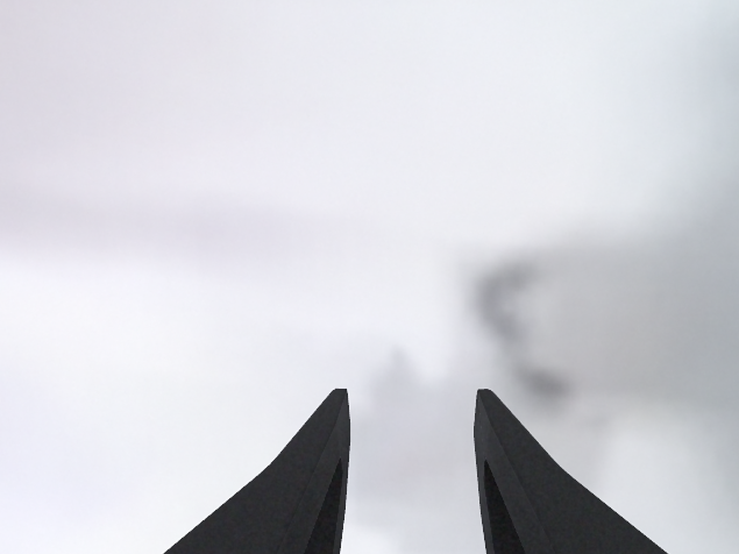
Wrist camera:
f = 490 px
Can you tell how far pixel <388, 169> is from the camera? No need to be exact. It's about 6 inches away.
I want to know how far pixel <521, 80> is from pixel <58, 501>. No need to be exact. They're about 10 inches apart.
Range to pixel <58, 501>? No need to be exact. It's about 9 inches away.
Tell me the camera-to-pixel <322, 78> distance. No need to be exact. 6 inches.
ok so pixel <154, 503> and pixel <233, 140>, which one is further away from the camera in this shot Looks like pixel <154, 503>.
